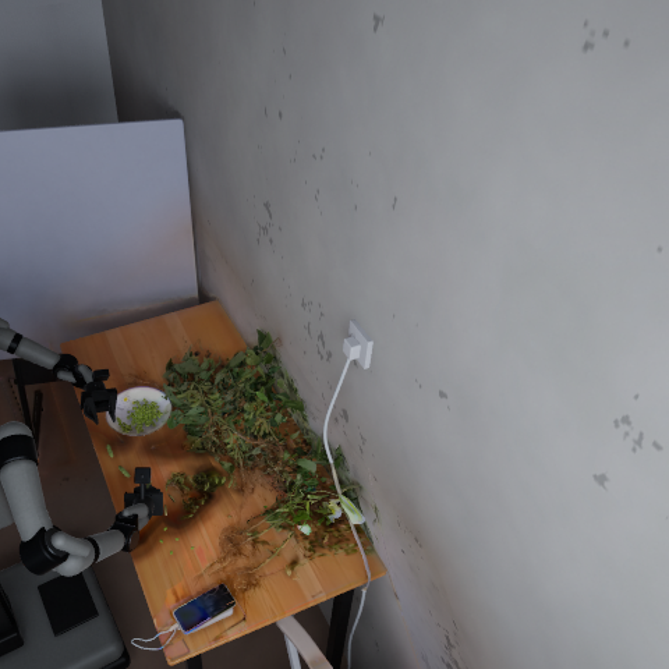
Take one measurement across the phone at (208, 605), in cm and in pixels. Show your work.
Actual span ≈ 14.6 cm
Opposite edges: (178, 624), (229, 593)
Span in the image = sqrt((229 - 178)^2 + (624 - 593)^2) = 60 px
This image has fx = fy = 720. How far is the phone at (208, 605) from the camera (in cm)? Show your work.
Distance = focal length * actual span / span in the image = 720 * 14.6 / 60 = 175.2 cm
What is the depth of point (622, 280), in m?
0.91
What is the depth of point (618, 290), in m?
0.92
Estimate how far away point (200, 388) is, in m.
2.27
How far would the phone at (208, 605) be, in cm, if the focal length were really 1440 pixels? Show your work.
Distance = focal length * actual span / span in the image = 1440 * 14.6 / 60 = 350.4 cm
